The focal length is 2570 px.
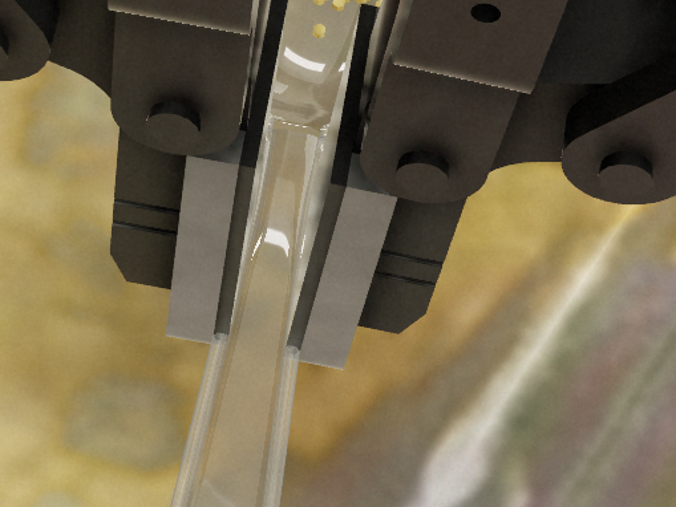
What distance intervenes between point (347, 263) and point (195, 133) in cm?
2.7

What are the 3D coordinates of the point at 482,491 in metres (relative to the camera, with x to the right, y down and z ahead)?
(0.018, 0.029, 0.315)

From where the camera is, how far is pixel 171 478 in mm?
312

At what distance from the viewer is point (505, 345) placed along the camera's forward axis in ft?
1.073

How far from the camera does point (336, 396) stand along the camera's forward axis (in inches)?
12.60

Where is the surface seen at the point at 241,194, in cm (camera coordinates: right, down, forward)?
(-0.9, -0.6, 24.8)

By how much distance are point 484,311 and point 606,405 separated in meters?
0.020

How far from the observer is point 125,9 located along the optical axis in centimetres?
21.7

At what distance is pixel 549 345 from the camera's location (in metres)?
0.327

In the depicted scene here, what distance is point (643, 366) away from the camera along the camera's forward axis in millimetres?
327

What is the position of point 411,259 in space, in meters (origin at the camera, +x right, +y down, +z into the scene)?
(0.007, 0.001, 0.261)

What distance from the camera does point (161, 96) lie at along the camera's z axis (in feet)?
0.769

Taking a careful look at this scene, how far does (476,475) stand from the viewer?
12.45 inches

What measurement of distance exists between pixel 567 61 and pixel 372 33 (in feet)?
0.083

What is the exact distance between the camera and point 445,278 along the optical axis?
1.083ft
